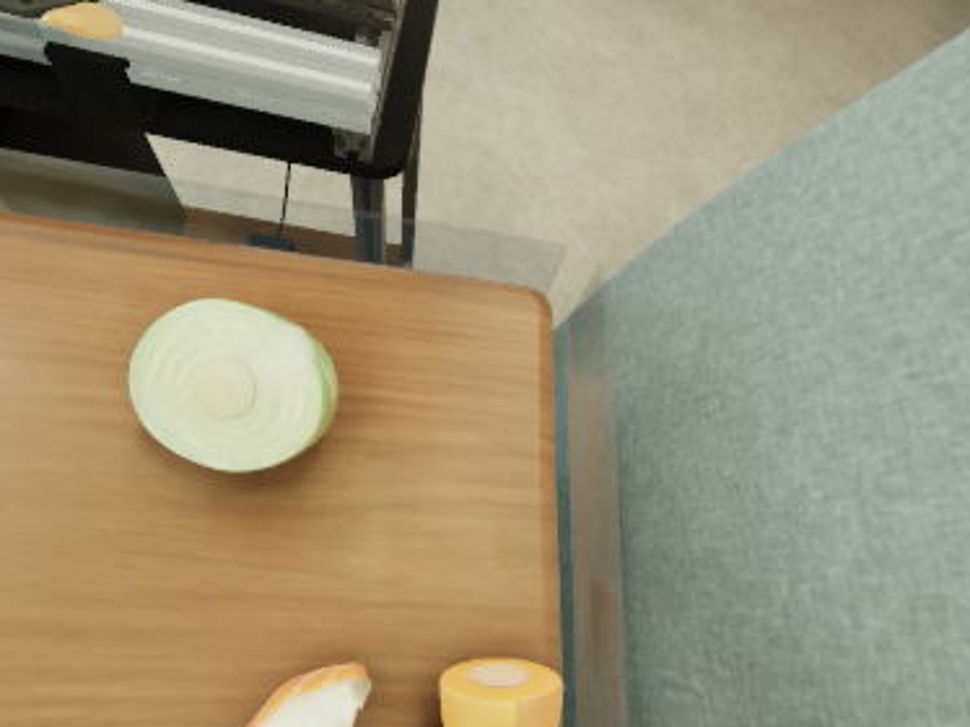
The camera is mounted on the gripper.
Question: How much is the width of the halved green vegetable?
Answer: Something like 6.2 cm.

